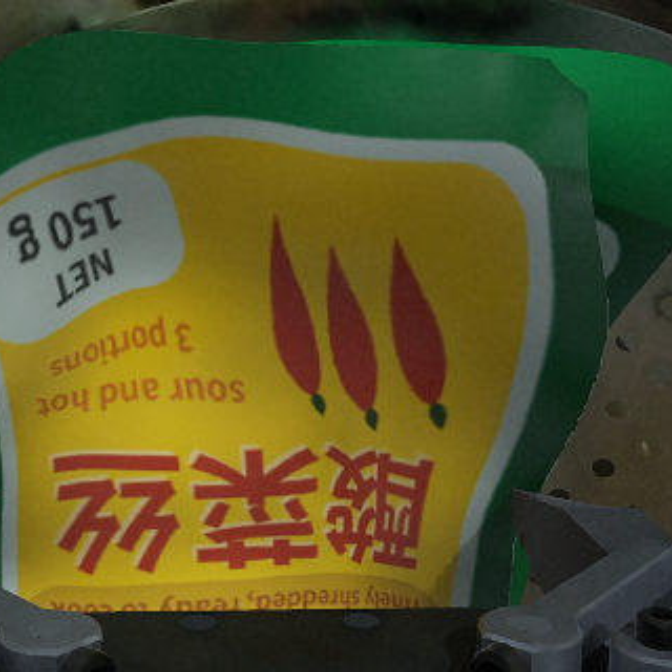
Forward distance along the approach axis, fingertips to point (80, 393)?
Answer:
0.5 inches
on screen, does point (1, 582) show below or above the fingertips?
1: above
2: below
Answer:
2: below
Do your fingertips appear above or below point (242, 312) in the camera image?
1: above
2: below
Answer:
2: below
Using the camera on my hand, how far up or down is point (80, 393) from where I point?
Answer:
up by 0.7 inches
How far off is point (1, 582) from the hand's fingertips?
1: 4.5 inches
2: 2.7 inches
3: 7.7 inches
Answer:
2: 2.7 inches
